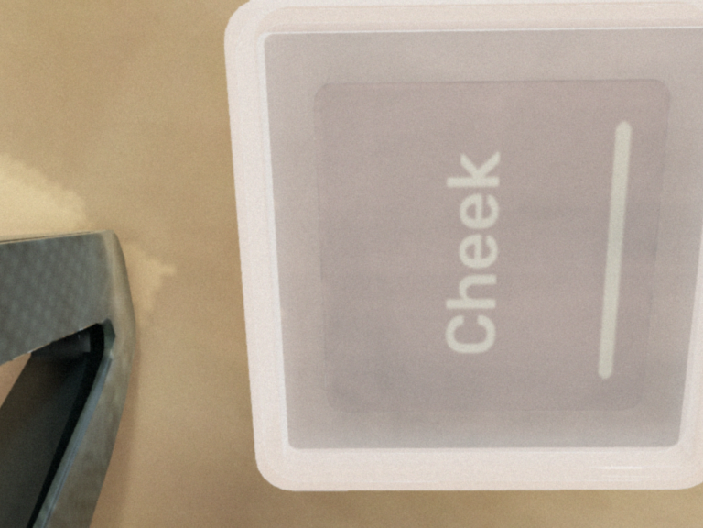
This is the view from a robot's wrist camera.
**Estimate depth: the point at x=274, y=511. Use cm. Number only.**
9.8

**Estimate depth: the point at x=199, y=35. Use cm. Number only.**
8.1

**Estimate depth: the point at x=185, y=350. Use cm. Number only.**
9.2

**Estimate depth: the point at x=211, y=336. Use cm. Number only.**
9.2

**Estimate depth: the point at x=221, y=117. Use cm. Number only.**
8.4

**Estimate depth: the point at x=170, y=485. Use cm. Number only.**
9.8

